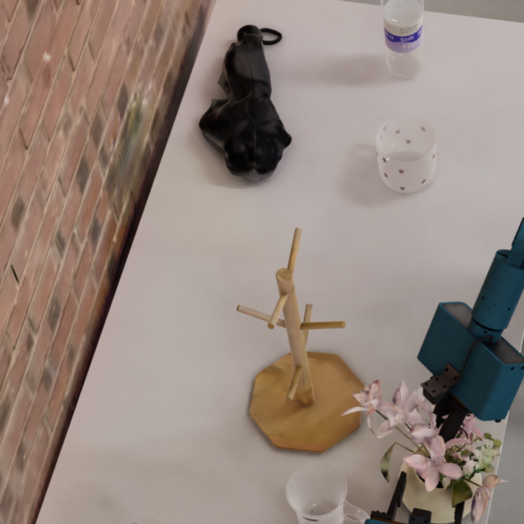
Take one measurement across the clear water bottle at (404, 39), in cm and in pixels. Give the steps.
True size ~ 5.9 cm
Edges: (384, 39), (422, 39)
Size in the image = 422 - 384 = 38 px
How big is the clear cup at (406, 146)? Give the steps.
True size ~ 11.8 cm
Edges: (406, 114), (406, 192)
Size in the image = 192 - 114 = 78 px
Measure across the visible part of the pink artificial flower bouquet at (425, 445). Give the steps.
True size ~ 21.1 cm
Edges: (351, 407), (498, 483)
Size in the image = sqrt((498 - 351)**2 + (483 - 407)**2) = 165 px
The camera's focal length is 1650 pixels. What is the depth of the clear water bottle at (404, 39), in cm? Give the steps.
Distance from the camera = focal length * true size / size in the image = 1650 * 5.9 / 38 = 256.2 cm
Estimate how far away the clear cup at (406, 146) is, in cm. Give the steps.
Distance from the camera = focal length * true size / size in the image = 1650 * 11.8 / 78 = 249.6 cm
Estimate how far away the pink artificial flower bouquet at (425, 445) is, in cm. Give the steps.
Distance from the camera = focal length * true size / size in the image = 1650 * 21.1 / 165 = 211.0 cm
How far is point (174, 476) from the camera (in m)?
2.315
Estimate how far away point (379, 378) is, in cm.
235.5
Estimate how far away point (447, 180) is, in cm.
252.2
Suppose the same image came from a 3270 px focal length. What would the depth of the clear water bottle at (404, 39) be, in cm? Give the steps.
Distance from the camera = focal length * true size / size in the image = 3270 * 5.9 / 38 = 507.7 cm
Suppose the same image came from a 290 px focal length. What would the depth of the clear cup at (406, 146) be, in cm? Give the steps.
Distance from the camera = focal length * true size / size in the image = 290 * 11.8 / 78 = 43.9 cm
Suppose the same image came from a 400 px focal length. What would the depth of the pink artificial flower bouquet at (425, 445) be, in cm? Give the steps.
Distance from the camera = focal length * true size / size in the image = 400 * 21.1 / 165 = 51.2 cm
